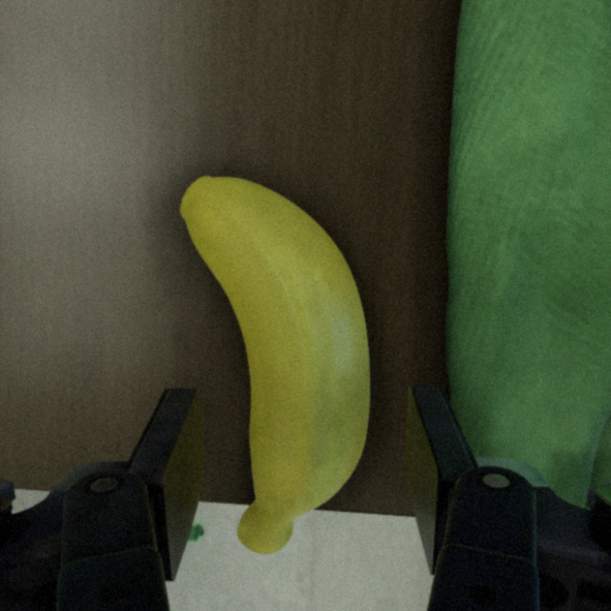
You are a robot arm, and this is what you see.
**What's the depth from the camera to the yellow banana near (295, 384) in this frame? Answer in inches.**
6.0 in.

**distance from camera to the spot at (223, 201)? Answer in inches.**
6.1 in.

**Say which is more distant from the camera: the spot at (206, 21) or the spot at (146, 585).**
The spot at (206, 21).

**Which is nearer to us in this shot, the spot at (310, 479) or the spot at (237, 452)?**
The spot at (310, 479).

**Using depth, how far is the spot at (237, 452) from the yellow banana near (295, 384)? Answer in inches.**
1.9 in.

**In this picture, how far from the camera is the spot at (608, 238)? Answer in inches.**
6.1 in.

